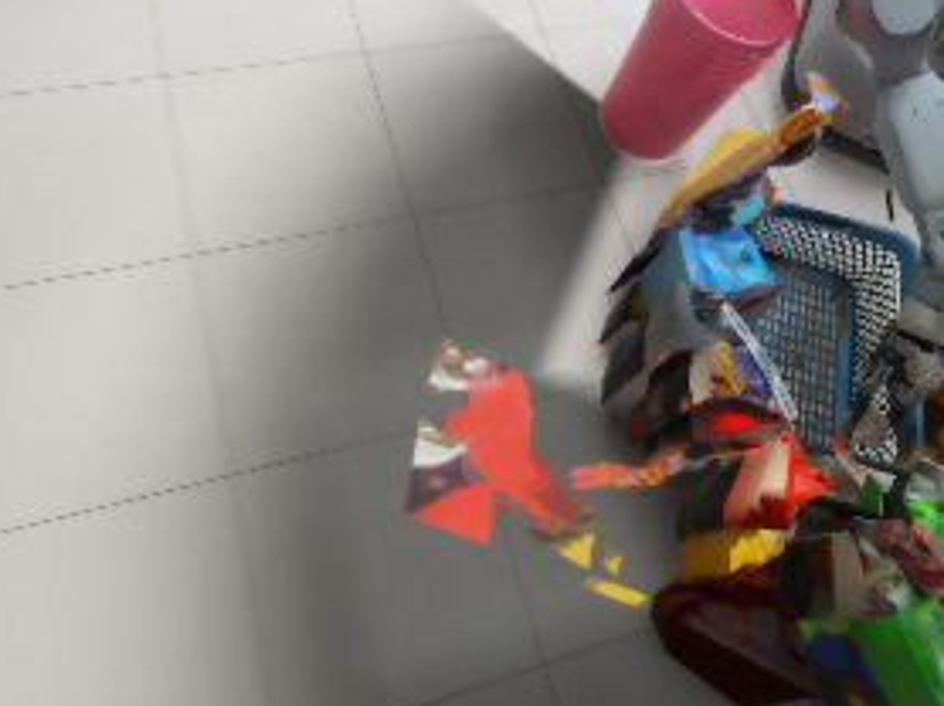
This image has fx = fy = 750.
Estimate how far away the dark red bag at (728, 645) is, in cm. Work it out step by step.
Actual size ≈ 18.9 cm
Opposite edges: (676, 661), (797, 625)
Apparent size = √((797 − 676)² + (661 − 625)²) = 126 px
Distance from the camera = focal length × actual size ÷ apparent size = 750 × 18.9 ÷ 126 = 112.5 cm
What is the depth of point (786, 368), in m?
1.407
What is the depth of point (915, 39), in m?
0.988
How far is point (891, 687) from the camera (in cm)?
103.9
